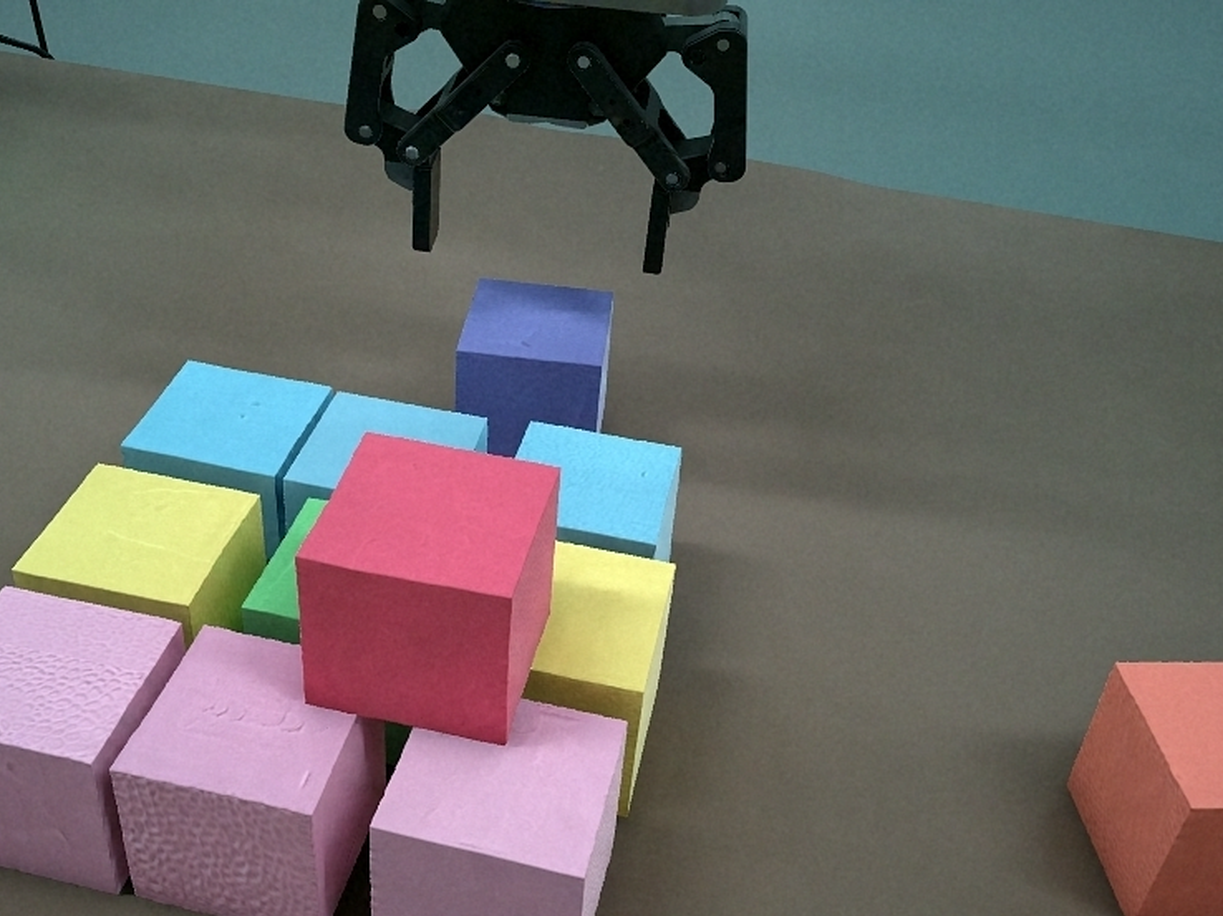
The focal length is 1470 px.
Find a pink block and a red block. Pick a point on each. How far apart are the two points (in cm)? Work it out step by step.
Pink block: at (232, 814), depth ≈ 41.2 cm
Red block: at (431, 567), depth ≈ 40.0 cm
Offset across the image ≈ 9.0 cm
Depth offset = 41.2 - 40.0 = 1.2 cm
Distance = √(offset across the image² + depth offset²) = √(9.0² + 1.2²) = 9.1 cm
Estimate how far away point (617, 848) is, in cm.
47.6
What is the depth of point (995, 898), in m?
0.469
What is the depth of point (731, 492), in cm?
63.0
